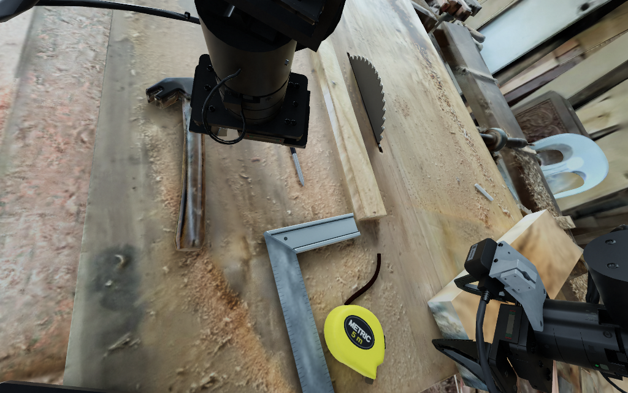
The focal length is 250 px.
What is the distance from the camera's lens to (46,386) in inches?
8.44

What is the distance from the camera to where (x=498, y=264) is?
9.38 inches

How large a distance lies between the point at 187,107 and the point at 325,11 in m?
0.350

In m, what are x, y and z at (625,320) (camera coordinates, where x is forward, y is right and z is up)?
(0.185, 0.233, -0.093)

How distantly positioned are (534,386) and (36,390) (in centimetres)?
45.4

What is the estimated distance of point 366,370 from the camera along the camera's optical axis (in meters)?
0.318

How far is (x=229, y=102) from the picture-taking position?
18.2 cm

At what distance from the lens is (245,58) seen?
0.447 ft

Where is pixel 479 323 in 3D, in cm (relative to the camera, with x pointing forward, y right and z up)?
(21.8, 14.6, -11.2)

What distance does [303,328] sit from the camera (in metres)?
0.335

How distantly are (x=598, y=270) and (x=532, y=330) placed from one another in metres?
0.097

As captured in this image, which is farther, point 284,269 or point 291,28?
point 284,269

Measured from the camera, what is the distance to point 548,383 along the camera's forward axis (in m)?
0.237

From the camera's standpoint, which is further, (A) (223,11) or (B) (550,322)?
(B) (550,322)

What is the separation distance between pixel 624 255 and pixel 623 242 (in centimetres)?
1.4

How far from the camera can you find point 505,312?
25.8 cm

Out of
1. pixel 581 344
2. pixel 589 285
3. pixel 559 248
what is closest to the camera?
pixel 581 344
